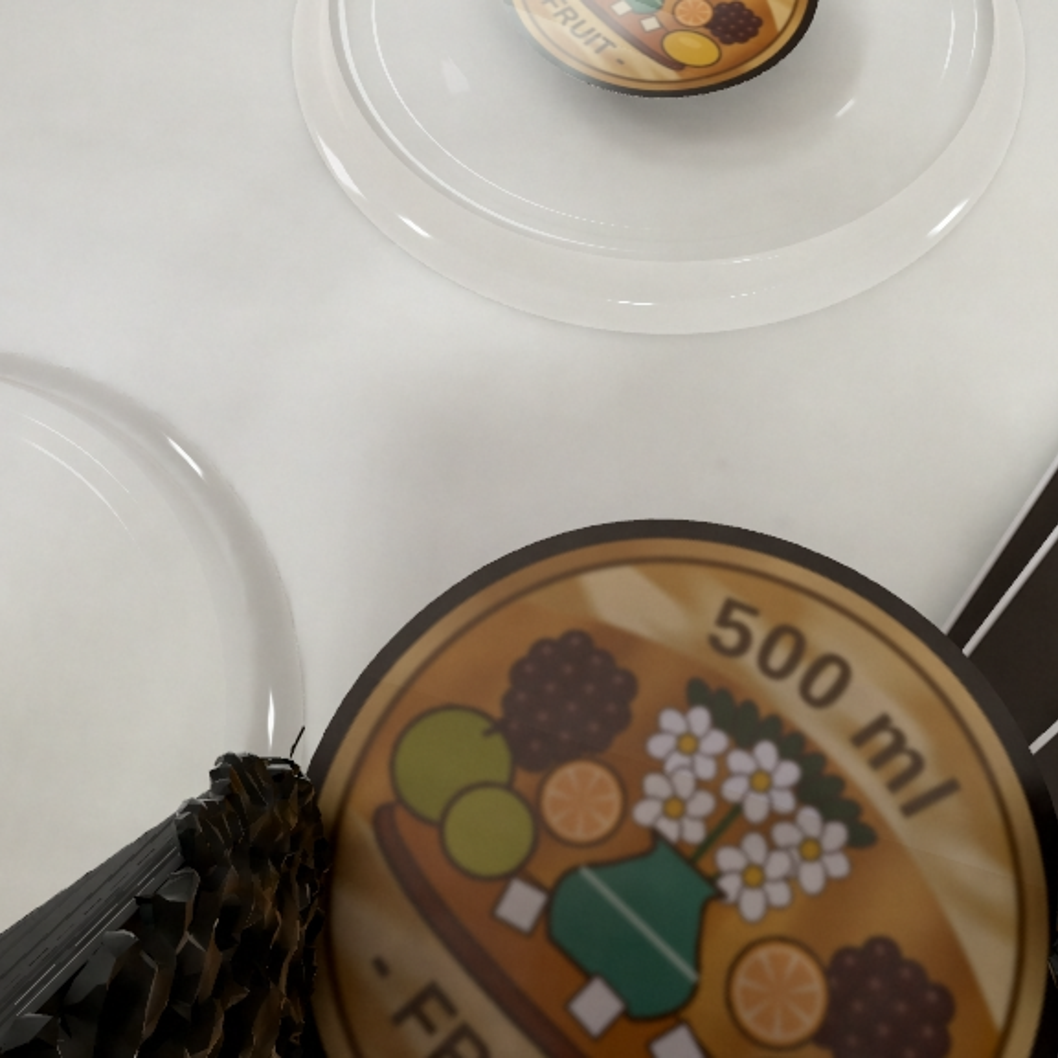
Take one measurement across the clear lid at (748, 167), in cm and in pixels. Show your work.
Actual size ~ 13.3 cm
Endpoints: (327, 167), (999, 167)
Apparent size = 999 - 327 = 672 px
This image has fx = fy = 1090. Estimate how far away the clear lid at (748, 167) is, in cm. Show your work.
Depth = focal length * actual size / apparent size = 1090 * 13.3 / 672 = 21.6 cm
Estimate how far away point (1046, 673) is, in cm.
17.3
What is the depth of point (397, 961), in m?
0.087
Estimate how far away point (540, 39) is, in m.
0.213
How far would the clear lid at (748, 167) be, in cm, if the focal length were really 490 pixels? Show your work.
Depth = focal length * actual size / apparent size = 490 * 13.3 / 672 = 9.7 cm
